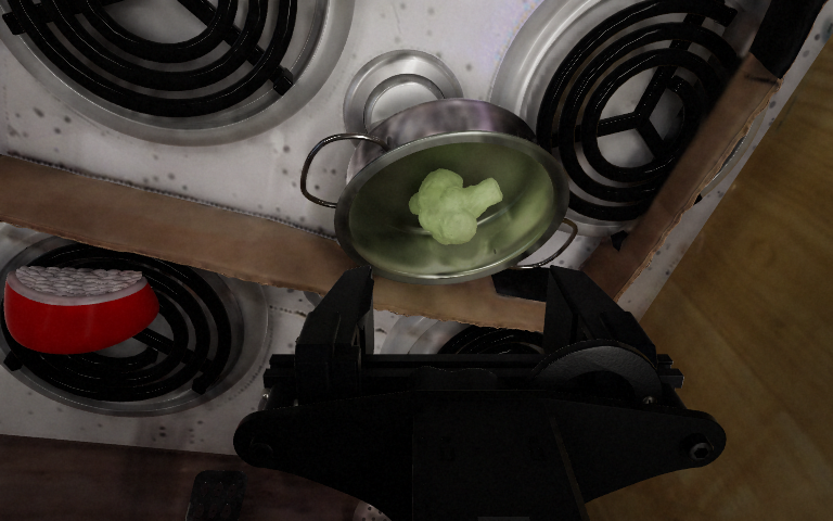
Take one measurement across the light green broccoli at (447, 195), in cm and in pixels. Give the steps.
True span ≈ 2.7 cm
Edge pixels: (425, 178), (475, 218)
Span in the image = sqrt((475 - 425)^2 + (218 - 178)^2) = 64 px
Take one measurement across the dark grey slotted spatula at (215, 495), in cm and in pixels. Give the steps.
True span ≈ 2.7 cm
Edge pixels: (190, 495), (244, 495)
Span in the image = 244 - 190 = 54 px
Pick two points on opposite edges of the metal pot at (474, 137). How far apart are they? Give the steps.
True span ≈ 8.8 cm
Edge pixels: (334, 214), (562, 168)
Span in the image = sqrt((562 - 334)^2 + (214 - 168)^2) = 233 px
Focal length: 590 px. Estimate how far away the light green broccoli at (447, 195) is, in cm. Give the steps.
Distance = focal length * true span / span in the image = 590 * 2.7 / 64 = 24.9 cm
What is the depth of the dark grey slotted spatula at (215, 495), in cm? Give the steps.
Distance = focal length * true span / span in the image = 590 * 2.7 / 54 = 29.5 cm
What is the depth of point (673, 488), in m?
0.297
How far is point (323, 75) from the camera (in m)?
0.230
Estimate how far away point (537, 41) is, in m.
0.234
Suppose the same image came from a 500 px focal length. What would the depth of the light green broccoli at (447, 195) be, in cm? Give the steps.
Distance = focal length * true span / span in the image = 500 * 2.7 / 64 = 21.1 cm
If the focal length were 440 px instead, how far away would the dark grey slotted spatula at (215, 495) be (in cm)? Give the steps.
Distance = focal length * true span / span in the image = 440 * 2.7 / 54 = 22.0 cm
